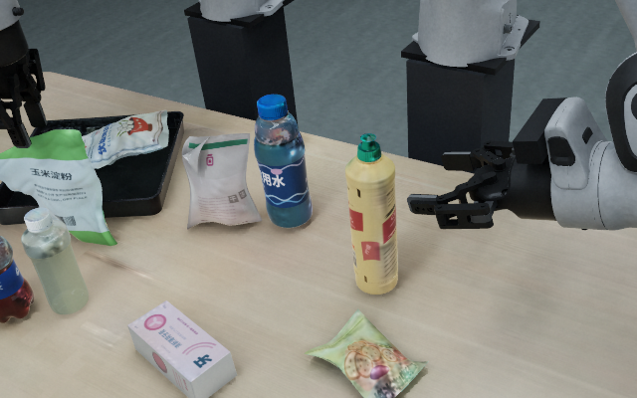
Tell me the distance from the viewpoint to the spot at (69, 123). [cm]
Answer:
138.8 cm.
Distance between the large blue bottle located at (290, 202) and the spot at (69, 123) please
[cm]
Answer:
54.2 cm.
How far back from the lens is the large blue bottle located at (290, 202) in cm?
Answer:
108.6 cm.
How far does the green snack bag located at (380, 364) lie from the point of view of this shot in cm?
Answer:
86.1 cm.
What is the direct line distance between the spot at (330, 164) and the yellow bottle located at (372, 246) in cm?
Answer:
34.3 cm.
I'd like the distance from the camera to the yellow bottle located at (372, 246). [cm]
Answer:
93.5 cm.
